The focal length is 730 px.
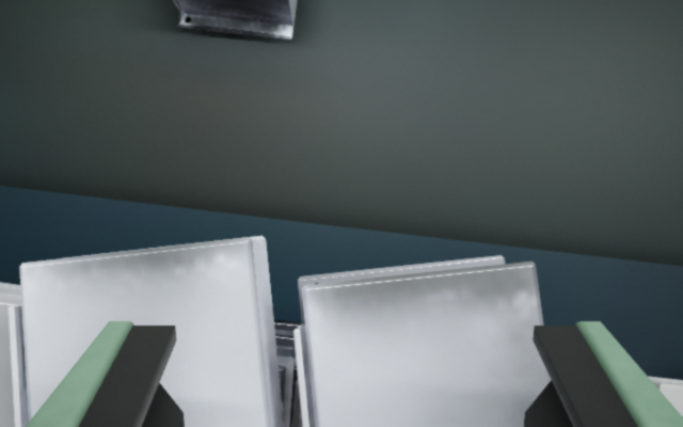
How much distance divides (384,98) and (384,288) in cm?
19.1

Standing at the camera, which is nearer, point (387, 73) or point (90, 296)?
point (90, 296)

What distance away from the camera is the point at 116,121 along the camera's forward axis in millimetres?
334

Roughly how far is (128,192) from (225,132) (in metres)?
0.05

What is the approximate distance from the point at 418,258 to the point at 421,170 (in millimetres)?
42

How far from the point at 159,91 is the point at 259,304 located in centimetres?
20.2

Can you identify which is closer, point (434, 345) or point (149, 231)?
point (434, 345)

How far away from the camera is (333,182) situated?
330mm

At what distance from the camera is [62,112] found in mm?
335

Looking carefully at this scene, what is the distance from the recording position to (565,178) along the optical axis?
0.33 meters

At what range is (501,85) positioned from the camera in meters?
0.34

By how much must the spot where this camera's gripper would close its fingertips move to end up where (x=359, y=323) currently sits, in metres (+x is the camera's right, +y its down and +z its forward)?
(0.001, -0.003, 0.016)

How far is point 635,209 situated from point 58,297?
259 millimetres

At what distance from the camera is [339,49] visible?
13.29 inches

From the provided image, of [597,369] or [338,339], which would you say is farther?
[338,339]

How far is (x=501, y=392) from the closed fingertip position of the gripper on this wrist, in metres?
0.04

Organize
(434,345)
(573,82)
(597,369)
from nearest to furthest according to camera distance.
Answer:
(597,369)
(434,345)
(573,82)

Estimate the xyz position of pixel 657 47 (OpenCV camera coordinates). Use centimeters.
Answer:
(14.6, -7.6, 33.7)

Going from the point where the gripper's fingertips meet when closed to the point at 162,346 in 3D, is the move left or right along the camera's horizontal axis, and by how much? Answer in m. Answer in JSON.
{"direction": "left", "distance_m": 0.032}

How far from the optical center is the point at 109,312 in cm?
15.7

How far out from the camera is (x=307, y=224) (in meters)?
0.32

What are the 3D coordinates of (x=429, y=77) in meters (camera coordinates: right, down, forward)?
(0.040, -0.062, 0.336)

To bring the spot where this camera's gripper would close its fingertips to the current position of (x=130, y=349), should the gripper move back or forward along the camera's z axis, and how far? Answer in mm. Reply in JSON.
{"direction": "back", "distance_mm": 19}

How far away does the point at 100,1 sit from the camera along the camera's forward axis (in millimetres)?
341

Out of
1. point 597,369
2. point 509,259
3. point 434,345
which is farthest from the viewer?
point 509,259

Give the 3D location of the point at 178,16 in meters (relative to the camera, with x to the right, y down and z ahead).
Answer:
(-0.075, -0.091, 0.338)

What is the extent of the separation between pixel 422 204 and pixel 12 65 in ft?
0.65
